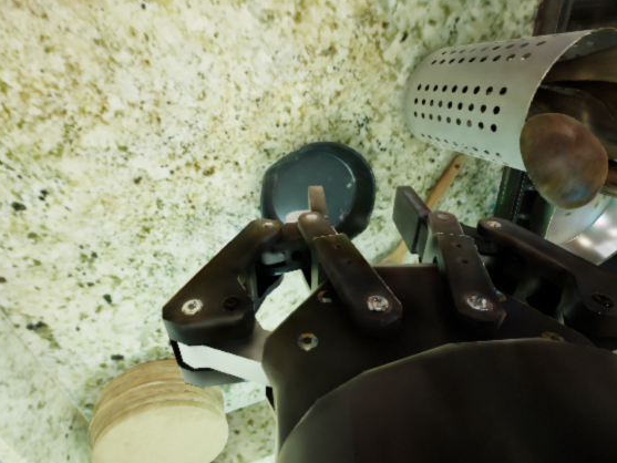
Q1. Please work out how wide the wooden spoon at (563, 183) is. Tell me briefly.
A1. Just about 7.3 cm.

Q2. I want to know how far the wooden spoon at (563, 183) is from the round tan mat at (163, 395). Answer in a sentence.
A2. My estimate is 49.8 cm.

